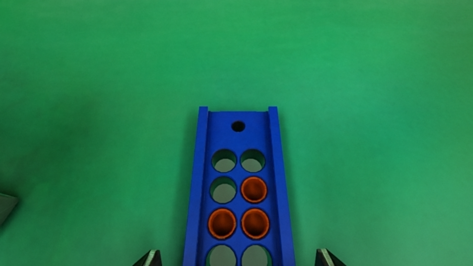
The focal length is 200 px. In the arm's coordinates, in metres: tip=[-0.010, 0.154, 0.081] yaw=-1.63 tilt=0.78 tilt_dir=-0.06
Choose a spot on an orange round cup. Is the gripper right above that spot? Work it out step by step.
Orange round cup: pixel (226, 220)
Spot straight below the gripper: (238, 248)
Error right in the picture ≈ -0.008 m
Error up in the picture ≈ 0.017 m
Picture right, in the arm's axes = (cos(yaw), sin(yaw)) = (cos(-1.63), sin(-1.63)) = (-0.059, -0.998)
Picture up, in the arm's axes = (-sin(yaw), cos(yaw)) = (0.998, -0.059)
Move = error right * picture right + error up * picture up = -0.008 * (-0.059, -0.998) + 0.017 * (0.998, -0.059) = (0.017, 0.007) m
Target = tip + move = (-0.010, 0.154) + (0.017, 0.007) = (0.007, 0.161) m
Length of the move = sqrt(0.017^2 + 0.007^2) = 0.018 m
Lined up (within 0.02 m)? 0.018 < 0.02, so yes
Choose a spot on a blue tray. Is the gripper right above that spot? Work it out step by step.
Blue tray: pixel (229, 160)
Spot straight below the gripper: (238, 248)
Error right in the picture ≈ -0.007 m
Error up in the picture ≈ 0.064 m
Picture right, in the arm's axes = (cos(yaw), sin(yaw)) = (cos(-1.63), sin(-1.63)) = (-0.059, -0.998)
Picture up, in the arm's axes = (-sin(yaw), cos(yaw)) = (0.998, -0.059)
Move = error right * picture right + error up * picture up = -0.007 * (-0.059, -0.998) + 0.064 * (0.998, -0.059) = (0.064, 0.003) m
Target = tip + move = (-0.010, 0.154) + (0.064, 0.003) = (0.054, 0.157) m
Length of the move = sqrt(0.064^2 + 0.003^2) = 0.064 m
Lined up (within 0.02 m)? 0.064 >= 0.02, so no
